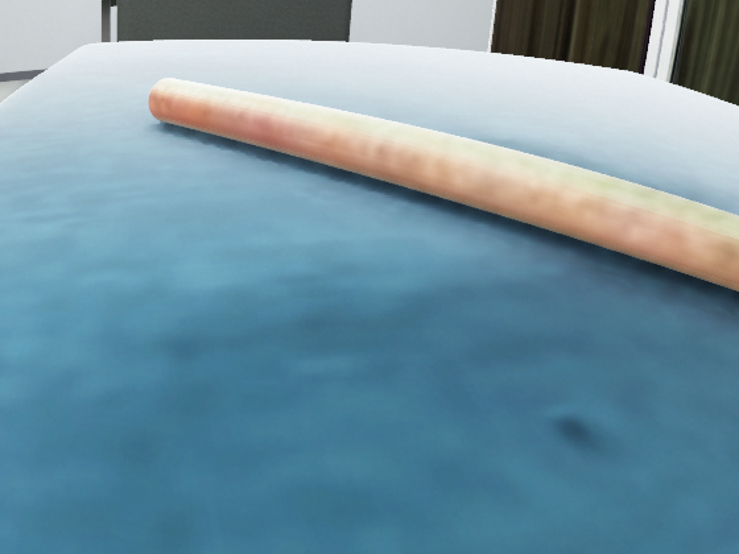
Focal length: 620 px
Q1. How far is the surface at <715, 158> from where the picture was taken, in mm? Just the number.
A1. 258

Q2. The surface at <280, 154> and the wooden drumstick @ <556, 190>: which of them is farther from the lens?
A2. surface at <280, 154>

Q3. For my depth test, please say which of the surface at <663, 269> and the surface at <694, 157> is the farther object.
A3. surface at <694, 157>

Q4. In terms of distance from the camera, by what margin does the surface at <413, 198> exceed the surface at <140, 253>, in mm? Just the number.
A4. 42

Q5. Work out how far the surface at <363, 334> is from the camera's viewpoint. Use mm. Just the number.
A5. 97

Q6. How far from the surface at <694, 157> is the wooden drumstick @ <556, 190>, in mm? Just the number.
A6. 162

